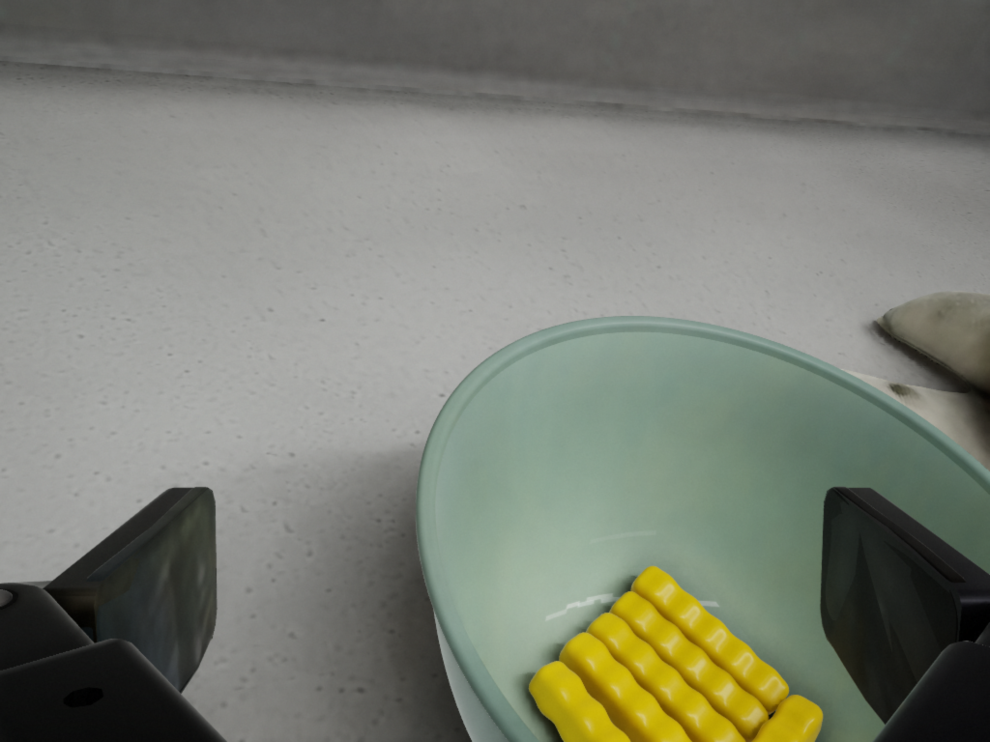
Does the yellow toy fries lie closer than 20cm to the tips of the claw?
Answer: Yes
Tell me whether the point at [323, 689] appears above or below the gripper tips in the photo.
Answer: Below
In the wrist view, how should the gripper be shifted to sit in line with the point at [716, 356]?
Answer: Right 6.3cm, up 0.6cm
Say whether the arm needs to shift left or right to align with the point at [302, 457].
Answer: Left
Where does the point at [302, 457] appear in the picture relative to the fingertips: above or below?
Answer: Above
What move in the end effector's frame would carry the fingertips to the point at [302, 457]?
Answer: Left 7.0cm, down 3.4cm, forward 16.7cm
